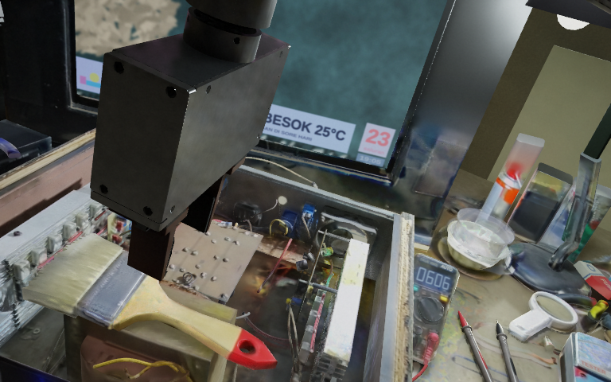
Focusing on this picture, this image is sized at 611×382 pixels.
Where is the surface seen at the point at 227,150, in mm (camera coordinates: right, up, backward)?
(-50, 26, -284)

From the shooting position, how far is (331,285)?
0.63 meters

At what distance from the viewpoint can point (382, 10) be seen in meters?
0.63

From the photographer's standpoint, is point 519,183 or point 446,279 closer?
point 446,279

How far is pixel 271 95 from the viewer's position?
328 millimetres

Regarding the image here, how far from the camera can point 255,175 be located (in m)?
0.62

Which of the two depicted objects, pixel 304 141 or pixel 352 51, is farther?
pixel 304 141

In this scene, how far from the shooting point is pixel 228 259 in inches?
19.67

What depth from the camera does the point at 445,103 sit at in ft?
2.31

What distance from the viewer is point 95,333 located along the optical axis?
369mm

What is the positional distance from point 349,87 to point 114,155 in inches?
20.23

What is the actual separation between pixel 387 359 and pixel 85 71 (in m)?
0.63

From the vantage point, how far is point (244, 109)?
27.9cm

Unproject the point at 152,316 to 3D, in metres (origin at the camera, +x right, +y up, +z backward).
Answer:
(-0.126, -0.103, -0.363)

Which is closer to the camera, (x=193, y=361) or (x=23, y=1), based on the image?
(x=193, y=361)

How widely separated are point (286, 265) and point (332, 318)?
209 mm

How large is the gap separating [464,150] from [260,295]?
0.42 m
